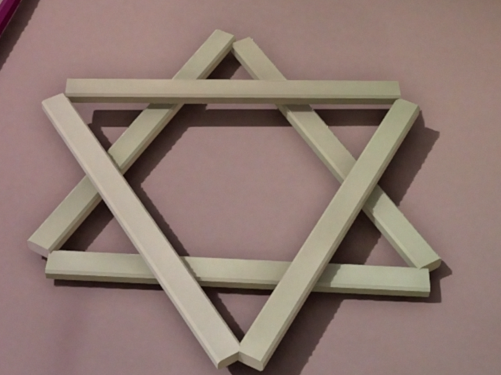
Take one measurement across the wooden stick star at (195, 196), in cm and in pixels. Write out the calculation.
Actual size ≈ 5.8 cm
Edges: (77, 185), (407, 218)
Apparent size = √((407 - 77)² + (218 - 185)²) = 332 px
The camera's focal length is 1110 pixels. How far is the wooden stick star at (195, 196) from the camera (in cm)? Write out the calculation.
Distance from the camera = focal length · actual size / apparent size = 1110 · 5.8 / 332 = 19.4 cm
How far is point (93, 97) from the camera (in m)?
0.21
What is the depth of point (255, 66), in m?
0.22
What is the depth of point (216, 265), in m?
0.18
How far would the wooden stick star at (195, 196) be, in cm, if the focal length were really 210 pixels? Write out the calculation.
Distance from the camera = focal length · actual size / apparent size = 210 · 5.8 / 332 = 3.7 cm
